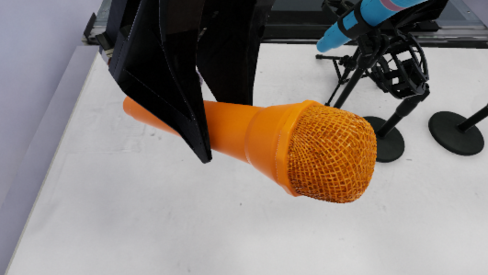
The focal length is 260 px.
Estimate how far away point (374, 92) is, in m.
0.632
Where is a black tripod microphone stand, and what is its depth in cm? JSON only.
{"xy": [348, 67], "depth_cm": 56.8}
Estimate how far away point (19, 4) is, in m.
0.501
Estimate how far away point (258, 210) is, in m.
0.459
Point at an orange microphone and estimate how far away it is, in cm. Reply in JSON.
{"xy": [339, 145], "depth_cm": 10.8}
